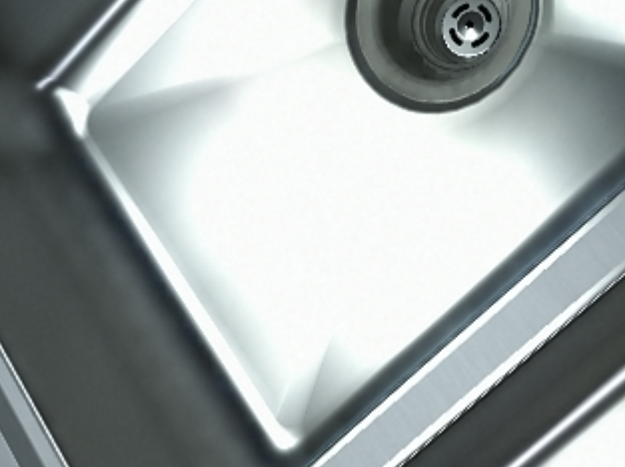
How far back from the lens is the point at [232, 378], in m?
0.668 meters
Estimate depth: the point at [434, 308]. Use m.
0.603 meters
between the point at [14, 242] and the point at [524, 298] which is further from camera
the point at [14, 242]
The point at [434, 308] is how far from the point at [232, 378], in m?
0.143 meters
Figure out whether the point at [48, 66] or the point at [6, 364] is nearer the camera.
the point at [6, 364]
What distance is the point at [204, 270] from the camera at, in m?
0.684 meters
